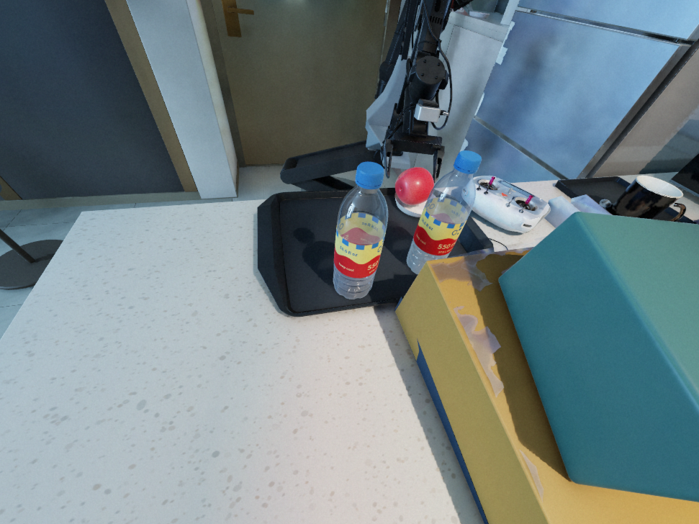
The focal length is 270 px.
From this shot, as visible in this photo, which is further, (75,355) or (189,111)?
(189,111)

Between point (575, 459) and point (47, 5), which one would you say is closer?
point (575, 459)

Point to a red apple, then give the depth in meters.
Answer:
(412, 191), 0.560 meters

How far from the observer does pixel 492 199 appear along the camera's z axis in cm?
55.9

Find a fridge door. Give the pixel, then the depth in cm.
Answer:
[592,70], 78.8 cm

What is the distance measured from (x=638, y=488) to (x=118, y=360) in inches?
19.47

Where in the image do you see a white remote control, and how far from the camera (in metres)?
(514, 217), 0.541 metres

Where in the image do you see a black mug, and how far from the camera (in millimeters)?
(641, 204), 577 millimeters

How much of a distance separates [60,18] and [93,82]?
0.23m

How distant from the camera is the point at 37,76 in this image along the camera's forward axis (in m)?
1.29

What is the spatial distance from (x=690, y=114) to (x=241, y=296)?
4.405 ft

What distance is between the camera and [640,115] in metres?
0.75

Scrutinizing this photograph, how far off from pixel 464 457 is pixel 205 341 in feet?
1.12

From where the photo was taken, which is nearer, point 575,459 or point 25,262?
point 575,459

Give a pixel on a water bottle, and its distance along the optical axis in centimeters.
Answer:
[451, 189], 35.2 centimeters

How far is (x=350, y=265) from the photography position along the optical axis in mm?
360

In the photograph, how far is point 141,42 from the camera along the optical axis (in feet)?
4.22

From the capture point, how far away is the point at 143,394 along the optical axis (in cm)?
31.3

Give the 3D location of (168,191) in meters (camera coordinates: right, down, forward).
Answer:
(-1.214, -0.471, 1.834)

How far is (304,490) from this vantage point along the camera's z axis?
26.7cm

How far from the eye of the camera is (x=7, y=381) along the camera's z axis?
0.31 metres

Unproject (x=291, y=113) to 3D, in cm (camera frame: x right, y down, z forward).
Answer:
(-43.8, -112.1, 204.0)
